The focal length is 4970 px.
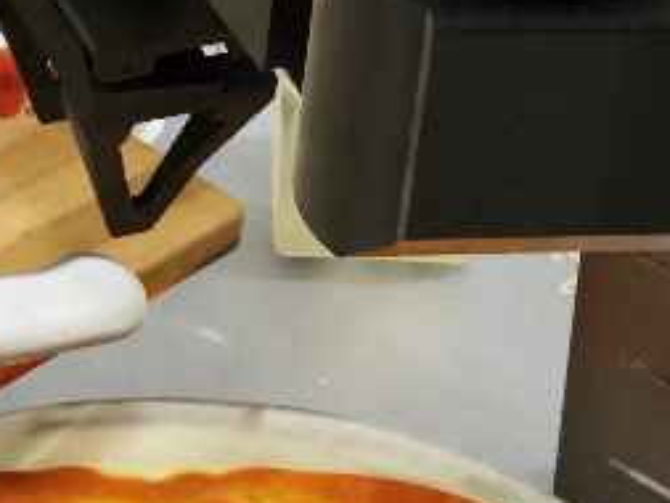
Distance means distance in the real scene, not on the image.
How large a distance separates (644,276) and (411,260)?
241 millimetres

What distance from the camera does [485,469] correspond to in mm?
1729

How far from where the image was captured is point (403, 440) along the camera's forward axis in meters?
1.741

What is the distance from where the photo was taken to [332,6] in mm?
1237

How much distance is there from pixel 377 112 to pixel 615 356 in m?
0.513

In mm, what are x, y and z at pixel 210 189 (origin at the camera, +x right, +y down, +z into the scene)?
(-44, -22, 1738)

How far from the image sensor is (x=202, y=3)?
153.1cm

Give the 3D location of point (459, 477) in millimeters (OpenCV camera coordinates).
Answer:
(43, 79, 1733)

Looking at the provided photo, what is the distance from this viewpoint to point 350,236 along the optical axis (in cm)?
125.7

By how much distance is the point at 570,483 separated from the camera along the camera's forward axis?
5.807 feet

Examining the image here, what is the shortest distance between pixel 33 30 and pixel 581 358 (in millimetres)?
284

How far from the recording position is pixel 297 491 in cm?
173.9

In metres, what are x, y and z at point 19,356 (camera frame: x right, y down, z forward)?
(-0.104, 0.034, 1.639)

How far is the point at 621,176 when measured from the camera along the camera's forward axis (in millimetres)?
1239

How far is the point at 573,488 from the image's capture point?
177.0 centimetres
